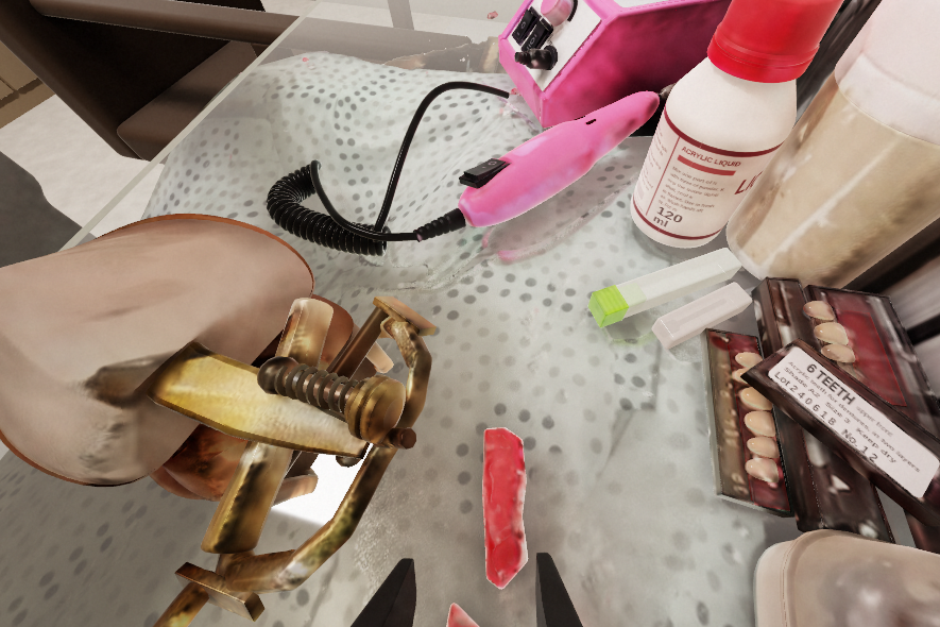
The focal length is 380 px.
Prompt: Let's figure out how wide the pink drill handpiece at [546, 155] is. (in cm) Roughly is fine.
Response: 3 centimetres

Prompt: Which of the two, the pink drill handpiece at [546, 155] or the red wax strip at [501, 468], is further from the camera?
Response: the pink drill handpiece

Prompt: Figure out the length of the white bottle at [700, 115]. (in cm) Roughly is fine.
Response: 7 centimetres

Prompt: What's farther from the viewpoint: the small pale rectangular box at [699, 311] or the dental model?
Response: the small pale rectangular box

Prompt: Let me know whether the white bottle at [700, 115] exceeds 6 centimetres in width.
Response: no

